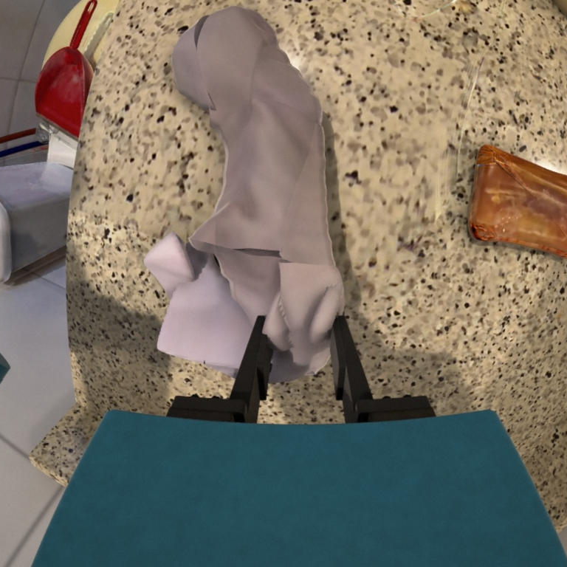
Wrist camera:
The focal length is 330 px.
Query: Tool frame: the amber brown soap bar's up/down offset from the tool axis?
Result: 72 mm up.
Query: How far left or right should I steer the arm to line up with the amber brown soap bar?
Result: 170 mm right.
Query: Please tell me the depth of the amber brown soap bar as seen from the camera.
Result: 178 mm.
